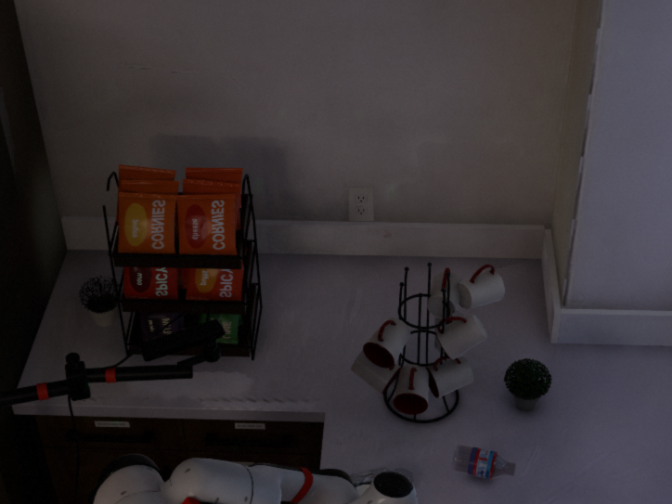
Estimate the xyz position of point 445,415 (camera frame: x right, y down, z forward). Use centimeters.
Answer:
(26.5, 39.7, 292.1)

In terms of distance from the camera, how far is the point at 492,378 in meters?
3.031

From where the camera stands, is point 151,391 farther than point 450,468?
Yes

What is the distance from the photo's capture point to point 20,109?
3.073 metres

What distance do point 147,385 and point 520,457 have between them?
37.20 inches

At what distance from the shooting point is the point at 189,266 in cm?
292.2

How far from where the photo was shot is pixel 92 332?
3.201 m

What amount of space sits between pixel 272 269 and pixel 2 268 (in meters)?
0.772

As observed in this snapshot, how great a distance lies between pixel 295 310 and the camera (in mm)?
3252

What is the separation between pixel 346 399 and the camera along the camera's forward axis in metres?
2.984

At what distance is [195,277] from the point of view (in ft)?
9.766

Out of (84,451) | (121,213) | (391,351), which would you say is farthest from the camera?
(84,451)

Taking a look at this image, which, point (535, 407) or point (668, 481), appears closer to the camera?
point (668, 481)

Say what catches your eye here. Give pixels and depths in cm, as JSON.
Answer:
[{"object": "small potted plant", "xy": [529, 397], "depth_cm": 290.8}, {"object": "small clear bottle", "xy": [463, 464], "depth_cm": 274.7}, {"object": "hanging mugs", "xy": [464, 337], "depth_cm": 277.7}]

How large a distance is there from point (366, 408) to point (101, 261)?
949mm

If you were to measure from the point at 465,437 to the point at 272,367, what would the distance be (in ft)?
1.761

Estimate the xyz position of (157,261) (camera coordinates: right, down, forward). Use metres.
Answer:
(-0.429, 0.023, 2.918)

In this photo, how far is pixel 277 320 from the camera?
3221mm
